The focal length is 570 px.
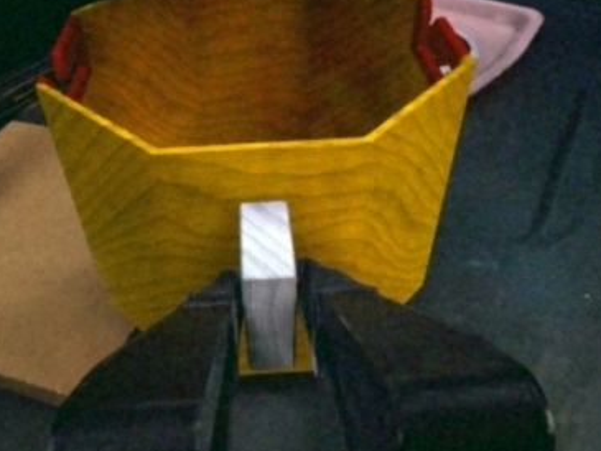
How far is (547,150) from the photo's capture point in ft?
1.073

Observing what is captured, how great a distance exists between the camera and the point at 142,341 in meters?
0.099

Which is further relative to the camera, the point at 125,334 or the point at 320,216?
the point at 125,334

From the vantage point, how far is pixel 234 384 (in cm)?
12.6

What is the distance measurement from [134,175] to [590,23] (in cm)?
42.0

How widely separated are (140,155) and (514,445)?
0.313 ft

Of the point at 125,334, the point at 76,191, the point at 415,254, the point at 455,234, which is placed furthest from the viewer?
the point at 455,234

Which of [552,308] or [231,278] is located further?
[552,308]

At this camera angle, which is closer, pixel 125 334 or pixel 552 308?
pixel 125 334

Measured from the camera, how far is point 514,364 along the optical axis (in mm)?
81

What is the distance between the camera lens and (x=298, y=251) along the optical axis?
0.152 meters

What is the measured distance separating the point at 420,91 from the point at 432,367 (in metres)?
0.137

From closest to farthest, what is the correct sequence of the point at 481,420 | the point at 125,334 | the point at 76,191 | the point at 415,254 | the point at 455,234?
the point at 481,420 → the point at 76,191 → the point at 415,254 → the point at 125,334 → the point at 455,234

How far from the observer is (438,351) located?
8.7 centimetres

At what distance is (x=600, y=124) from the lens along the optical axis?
0.345 m

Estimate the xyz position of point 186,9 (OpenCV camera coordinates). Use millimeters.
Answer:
(-44, -84, 220)

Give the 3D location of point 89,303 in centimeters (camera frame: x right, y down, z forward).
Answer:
(-8.6, 3.2, 22.9)

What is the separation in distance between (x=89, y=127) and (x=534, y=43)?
37.1 cm

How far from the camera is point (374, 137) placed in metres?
0.132

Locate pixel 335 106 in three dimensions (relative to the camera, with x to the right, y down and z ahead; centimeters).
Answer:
(1.4, -5.1, 24.5)

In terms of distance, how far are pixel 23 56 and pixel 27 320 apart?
23.6 cm

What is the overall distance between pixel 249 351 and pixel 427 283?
13.4 cm

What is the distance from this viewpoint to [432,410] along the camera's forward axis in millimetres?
75
